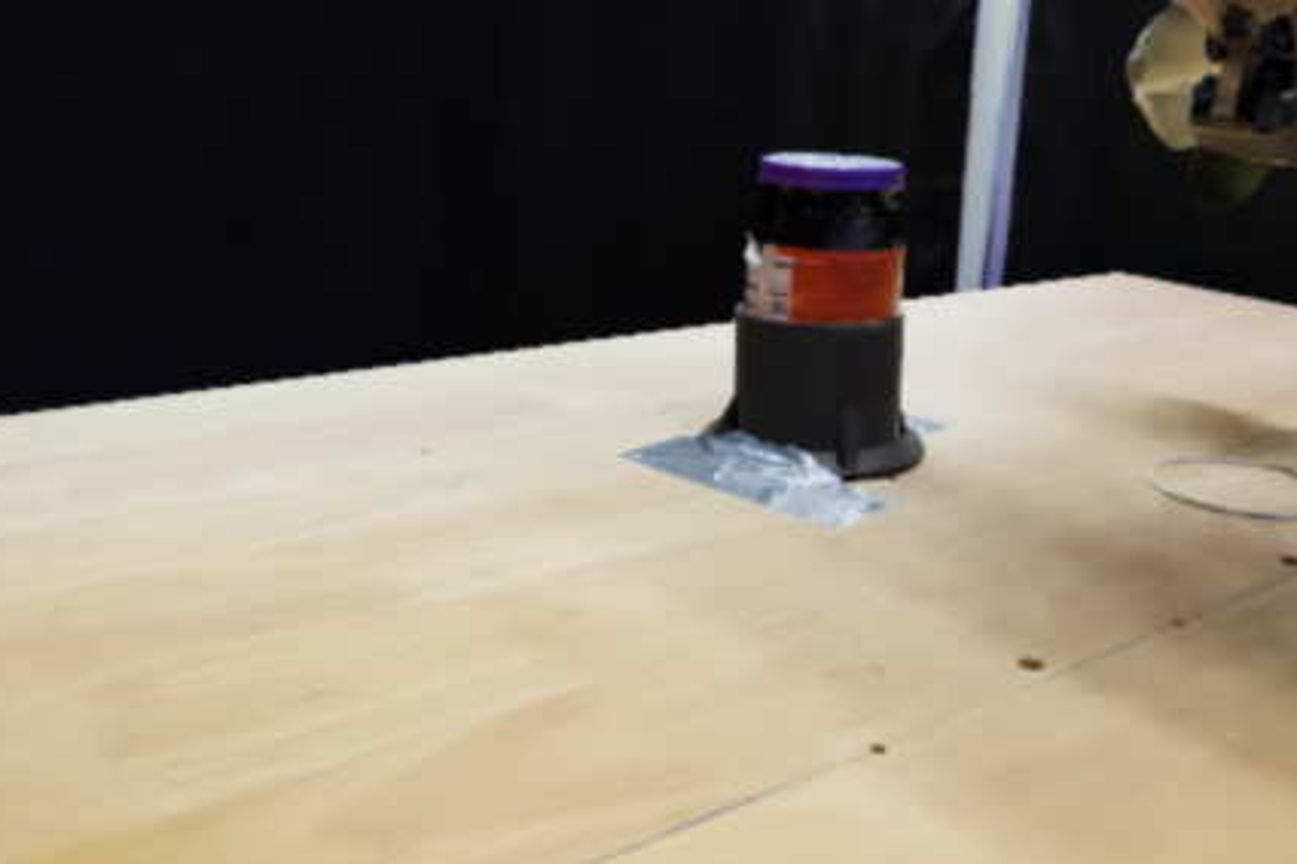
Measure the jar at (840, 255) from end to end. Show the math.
Real size ≈ 7.0 cm
Opposite edges: (747, 249), (903, 260)
Size in the image = √((903 - 747)² + (260 - 249)²) = 156 px
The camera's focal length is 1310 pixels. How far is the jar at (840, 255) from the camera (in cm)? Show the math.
Depth = focal length × real size / size in the image = 1310 × 7.0 / 156 = 58.8 cm
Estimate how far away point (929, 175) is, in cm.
131.4
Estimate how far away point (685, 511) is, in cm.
53.6
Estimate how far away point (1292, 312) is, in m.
1.011
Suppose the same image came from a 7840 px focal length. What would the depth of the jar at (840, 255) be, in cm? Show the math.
Depth = focal length × real size / size in the image = 7840 × 7.0 / 156 = 351.8 cm
